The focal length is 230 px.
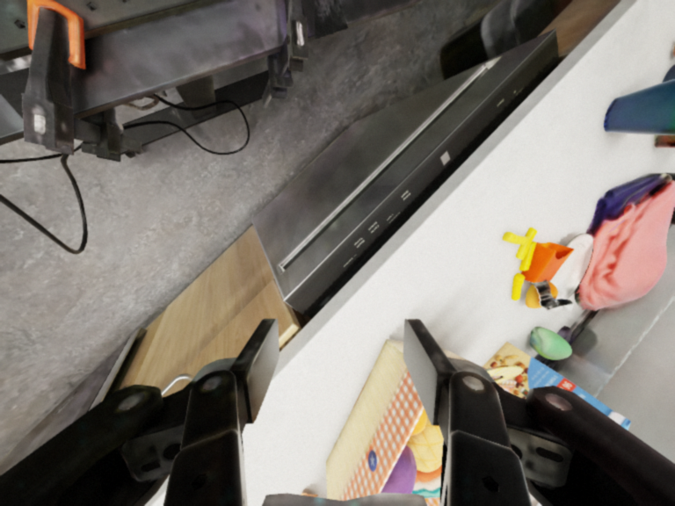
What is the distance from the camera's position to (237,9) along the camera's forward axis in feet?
0.78

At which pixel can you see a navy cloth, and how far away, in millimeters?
[633, 193], 477 millimeters

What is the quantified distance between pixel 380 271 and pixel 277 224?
16.05 inches

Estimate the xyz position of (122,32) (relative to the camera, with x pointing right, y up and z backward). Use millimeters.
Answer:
(-193, 198, -210)

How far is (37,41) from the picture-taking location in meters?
0.17

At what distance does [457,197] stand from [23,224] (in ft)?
4.11

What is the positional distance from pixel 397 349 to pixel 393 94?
122.9 centimetres

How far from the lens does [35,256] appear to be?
789mm

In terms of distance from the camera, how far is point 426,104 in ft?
1.70

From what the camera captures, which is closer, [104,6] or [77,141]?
[104,6]

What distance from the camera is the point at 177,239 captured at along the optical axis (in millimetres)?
943

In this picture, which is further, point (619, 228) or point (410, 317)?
point (619, 228)

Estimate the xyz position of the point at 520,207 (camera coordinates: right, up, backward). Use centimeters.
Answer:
(28.7, 7.1, -36.7)

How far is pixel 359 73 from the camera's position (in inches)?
40.71

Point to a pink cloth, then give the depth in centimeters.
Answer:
(618,257), 51.6 centimeters

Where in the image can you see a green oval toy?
(539,342)

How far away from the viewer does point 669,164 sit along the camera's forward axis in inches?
21.96

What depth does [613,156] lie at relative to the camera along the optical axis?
1.437 ft

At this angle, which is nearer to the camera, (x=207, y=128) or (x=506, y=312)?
(x=506, y=312)

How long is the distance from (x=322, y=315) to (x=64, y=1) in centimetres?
35.7
